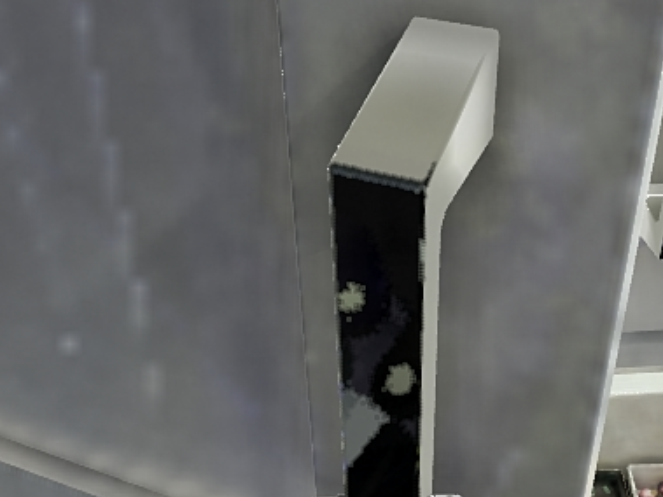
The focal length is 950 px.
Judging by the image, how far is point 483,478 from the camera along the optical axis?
0.186m

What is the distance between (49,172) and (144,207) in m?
0.022

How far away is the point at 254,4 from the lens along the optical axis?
15.3 cm

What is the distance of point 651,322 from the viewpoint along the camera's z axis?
0.374 m

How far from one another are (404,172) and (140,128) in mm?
80

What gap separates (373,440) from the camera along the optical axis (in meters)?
0.145

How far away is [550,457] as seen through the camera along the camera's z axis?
17.5 centimetres

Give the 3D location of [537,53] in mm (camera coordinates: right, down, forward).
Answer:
(28, -27, 129)

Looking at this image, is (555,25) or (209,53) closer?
(555,25)

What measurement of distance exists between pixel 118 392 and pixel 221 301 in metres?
0.052

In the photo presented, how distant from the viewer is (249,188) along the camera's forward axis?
6.98 inches

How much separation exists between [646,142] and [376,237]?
42 mm

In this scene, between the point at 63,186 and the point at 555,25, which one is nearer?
the point at 555,25

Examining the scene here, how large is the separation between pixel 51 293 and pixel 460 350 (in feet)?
0.339

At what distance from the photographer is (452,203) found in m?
0.150

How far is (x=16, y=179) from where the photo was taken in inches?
8.05

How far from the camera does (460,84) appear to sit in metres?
0.123

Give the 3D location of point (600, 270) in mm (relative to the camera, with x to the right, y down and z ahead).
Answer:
(42, 3, 146)

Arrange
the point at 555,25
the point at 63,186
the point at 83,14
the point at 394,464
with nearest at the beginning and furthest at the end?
the point at 555,25 < the point at 394,464 < the point at 83,14 < the point at 63,186

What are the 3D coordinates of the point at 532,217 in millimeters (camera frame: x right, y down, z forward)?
(31, -5, 145)

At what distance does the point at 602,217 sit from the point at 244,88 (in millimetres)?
64

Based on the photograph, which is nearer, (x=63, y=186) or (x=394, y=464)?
(x=394, y=464)

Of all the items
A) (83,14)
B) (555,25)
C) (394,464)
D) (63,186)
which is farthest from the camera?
(63,186)
